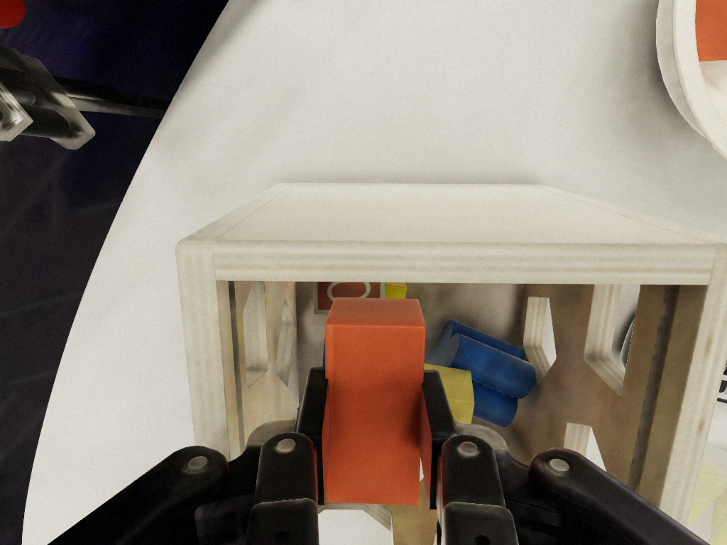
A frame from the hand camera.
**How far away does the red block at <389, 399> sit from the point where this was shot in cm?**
approximately 14.2 centimeters

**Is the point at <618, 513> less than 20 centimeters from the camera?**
yes

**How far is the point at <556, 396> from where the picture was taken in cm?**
approximately 20.7 centimeters

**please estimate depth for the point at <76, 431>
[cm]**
approximately 29.3 centimeters

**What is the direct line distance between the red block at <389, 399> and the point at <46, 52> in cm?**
approximately 110.0 centimeters

